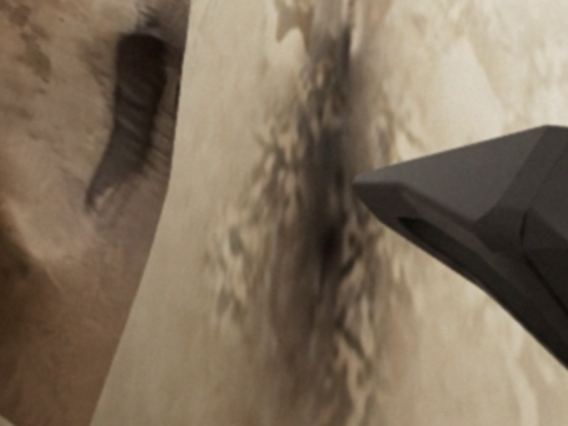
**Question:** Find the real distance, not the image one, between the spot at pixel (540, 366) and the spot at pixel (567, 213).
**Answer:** 26.7 inches

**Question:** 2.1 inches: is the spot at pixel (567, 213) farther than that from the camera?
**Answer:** yes

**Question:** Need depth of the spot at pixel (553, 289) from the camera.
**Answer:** 4.3 inches

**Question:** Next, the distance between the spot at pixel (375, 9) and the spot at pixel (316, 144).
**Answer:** 8.1 inches

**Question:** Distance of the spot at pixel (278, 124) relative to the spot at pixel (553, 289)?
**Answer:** 31.8 inches

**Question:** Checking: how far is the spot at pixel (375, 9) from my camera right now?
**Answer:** 37.6 inches

